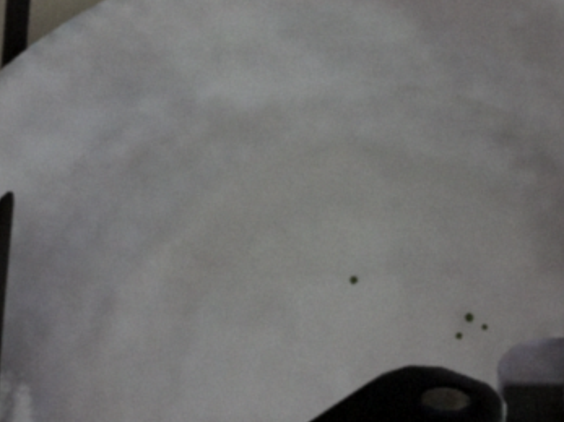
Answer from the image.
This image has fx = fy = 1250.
Q: how far is it the surface at (330, 286) to the surface at (249, 8)
A: 6.2 cm.
Q: Is the surface at (249, 8) nearer the camera than the surface at (238, 254), or is it the reverse?
A: The surface at (249, 8).
Q: What's the depth to the surface at (330, 286)?
A: 24.9 cm.
Q: 11 cm: is the surface at (444, 297) farther than that from the camera? Answer yes or no.
A: Yes.
